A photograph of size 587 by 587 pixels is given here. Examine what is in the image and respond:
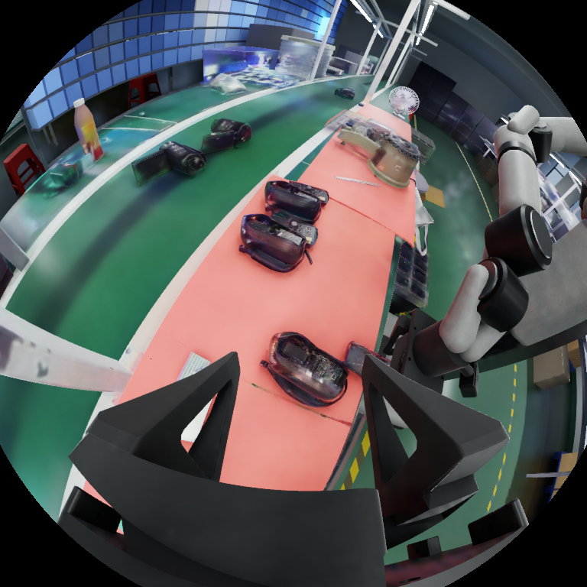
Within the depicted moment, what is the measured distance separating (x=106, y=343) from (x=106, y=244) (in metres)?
0.191

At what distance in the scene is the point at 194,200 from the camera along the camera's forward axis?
40.3cm

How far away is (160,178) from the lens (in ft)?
1.356

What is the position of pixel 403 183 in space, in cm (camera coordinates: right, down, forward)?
(31.5, -31.7, 54.9)

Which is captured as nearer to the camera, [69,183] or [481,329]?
[481,329]

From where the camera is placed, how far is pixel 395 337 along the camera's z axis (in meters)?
0.286

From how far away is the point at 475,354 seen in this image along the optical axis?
16.2 cm

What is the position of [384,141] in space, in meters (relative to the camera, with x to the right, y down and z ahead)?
(0.252, -0.421, 0.496)

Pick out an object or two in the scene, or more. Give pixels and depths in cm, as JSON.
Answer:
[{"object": "cylindrical machine", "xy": [402, 156], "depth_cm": 47.8}, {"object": "black housing", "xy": [302, 360], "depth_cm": 27.0}, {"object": "white tote bag", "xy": [421, 220], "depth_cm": 86.4}]

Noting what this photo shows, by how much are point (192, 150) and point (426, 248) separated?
88.6cm

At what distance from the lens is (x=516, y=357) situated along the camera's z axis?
394mm

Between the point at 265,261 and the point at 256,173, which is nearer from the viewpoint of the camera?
the point at 265,261

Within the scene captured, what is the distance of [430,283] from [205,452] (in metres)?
1.654

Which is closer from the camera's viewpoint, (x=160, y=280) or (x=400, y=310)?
(x=160, y=280)

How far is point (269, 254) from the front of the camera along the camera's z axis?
1.112 ft

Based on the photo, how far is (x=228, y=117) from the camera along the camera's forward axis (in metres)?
0.596

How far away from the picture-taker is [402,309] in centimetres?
107.3

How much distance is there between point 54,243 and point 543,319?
39.71 inches
